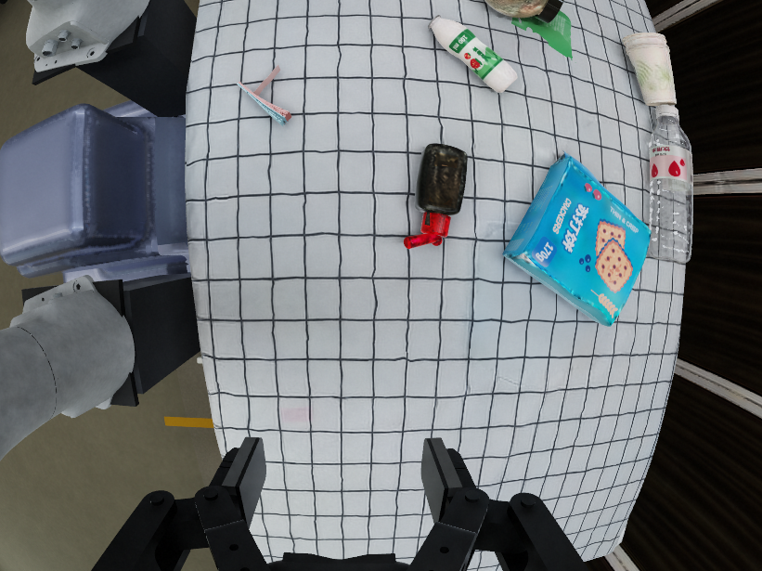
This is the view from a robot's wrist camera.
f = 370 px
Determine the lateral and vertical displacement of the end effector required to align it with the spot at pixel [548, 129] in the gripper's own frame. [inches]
9.7 inches to the right, 9.4 inches up
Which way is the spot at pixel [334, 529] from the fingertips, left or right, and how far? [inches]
0.8 inches to the left
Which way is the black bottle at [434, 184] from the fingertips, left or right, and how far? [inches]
3.5 inches to the right
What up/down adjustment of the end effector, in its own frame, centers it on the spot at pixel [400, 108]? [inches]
9.5 inches up
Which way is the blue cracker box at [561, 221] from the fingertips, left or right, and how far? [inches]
9.1 inches to the right
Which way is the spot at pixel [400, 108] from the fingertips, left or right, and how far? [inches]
2.3 inches to the right
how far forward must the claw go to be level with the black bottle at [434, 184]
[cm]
about 24.1 centimetres
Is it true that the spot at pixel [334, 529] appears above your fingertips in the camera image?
no
